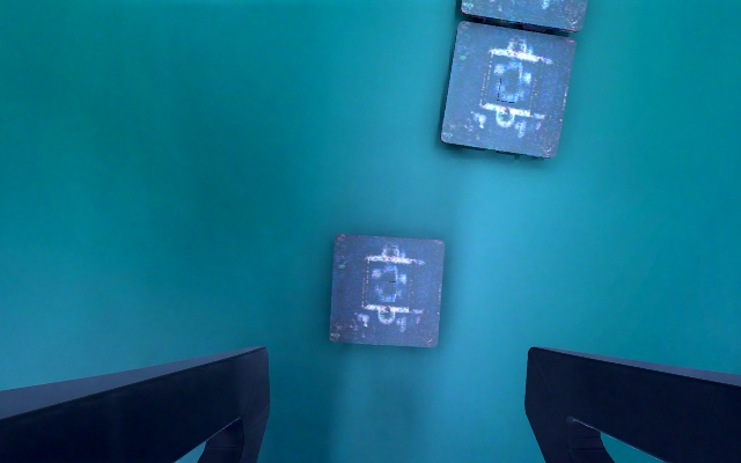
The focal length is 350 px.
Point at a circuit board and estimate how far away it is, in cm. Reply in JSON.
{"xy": [378, 308], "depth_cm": 12.2}
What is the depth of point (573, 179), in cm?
12.1
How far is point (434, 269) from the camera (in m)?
0.12
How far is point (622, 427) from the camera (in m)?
0.04
